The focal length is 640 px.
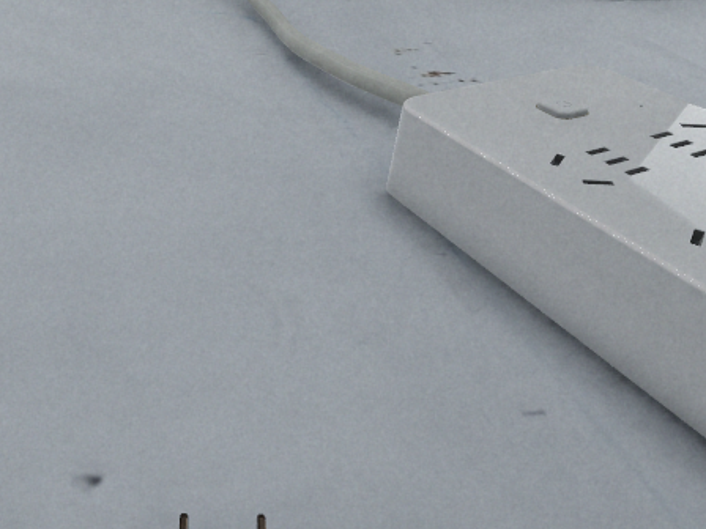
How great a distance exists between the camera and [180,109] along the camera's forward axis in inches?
10.88

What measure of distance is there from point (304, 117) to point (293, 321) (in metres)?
0.134

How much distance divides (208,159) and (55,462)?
0.144 m

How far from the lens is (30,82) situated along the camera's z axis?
0.935 feet

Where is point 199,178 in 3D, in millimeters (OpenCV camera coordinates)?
(-56, -30, 229)

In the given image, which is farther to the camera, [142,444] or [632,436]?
[632,436]

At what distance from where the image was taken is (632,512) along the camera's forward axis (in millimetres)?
137

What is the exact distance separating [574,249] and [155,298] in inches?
4.22

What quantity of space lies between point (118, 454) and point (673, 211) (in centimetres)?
14.3

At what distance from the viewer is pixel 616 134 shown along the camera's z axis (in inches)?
8.40

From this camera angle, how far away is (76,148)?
0.238 m

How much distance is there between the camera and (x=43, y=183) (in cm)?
21.4

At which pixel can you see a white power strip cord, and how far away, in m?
[257, 0], 0.377 m

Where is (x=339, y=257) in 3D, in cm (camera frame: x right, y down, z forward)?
(-0.6, -0.1, 19.9)

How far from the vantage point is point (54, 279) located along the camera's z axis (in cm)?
17.1

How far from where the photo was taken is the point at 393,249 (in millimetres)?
206
